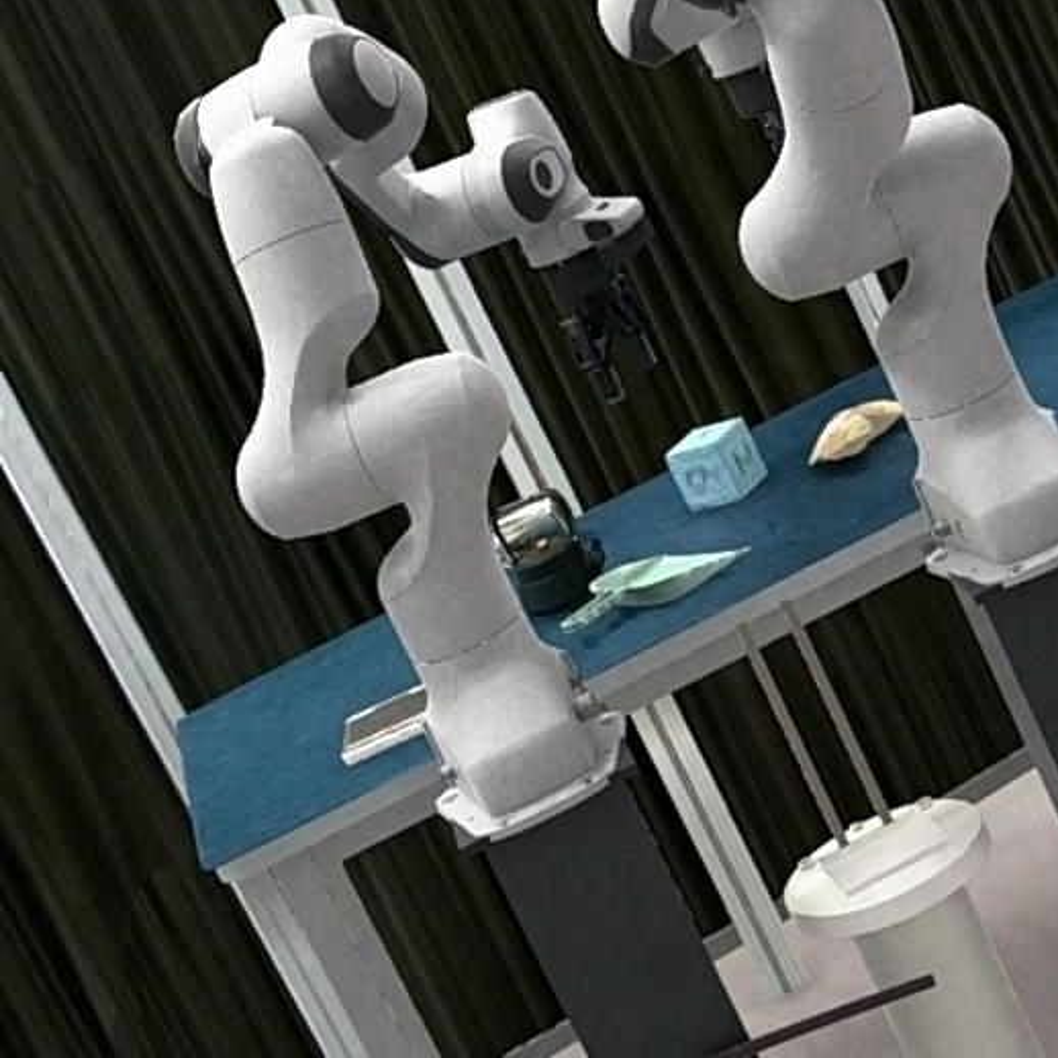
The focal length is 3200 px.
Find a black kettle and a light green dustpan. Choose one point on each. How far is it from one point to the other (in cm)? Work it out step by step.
Black kettle: pixel (574, 572), depth ~ 334.6 cm
Light green dustpan: pixel (650, 581), depth ~ 332.3 cm
Gap in the image plane ~ 7.9 cm
Depth gap = 334.6 - 332.3 = 2.3 cm
Straight-line distance = sqrt(gap in the image plane**2 + depth gap**2) = sqrt(7.9**2 + 2.3**2) = 8.2 cm
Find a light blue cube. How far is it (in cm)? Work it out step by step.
Pixel: (728, 466)
Edges: (678, 482), (755, 447)
Apparent span = sqrt((755 - 678)**2 + (482 - 447)**2) = 85 px
Physical span ~ 9.3 cm
Depth = focal length * physical span / apparent span = 3200 * 9.3 / 85 = 350.1 cm
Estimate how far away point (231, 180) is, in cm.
282.7
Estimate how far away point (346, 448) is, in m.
2.803
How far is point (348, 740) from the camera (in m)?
3.208
